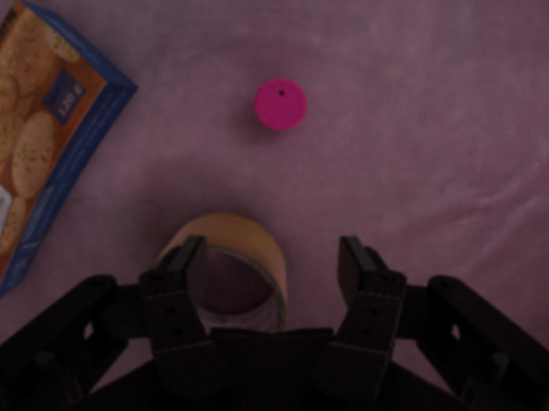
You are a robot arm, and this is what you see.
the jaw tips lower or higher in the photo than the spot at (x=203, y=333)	higher
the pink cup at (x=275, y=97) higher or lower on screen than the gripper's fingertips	higher
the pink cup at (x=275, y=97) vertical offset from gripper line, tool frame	up by 6.7 centimetres
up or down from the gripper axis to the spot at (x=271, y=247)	down
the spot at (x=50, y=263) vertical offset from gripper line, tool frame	down by 5.3 centimetres
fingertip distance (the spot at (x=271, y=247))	7.2 centimetres
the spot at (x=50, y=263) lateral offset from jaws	left by 18.2 centimetres
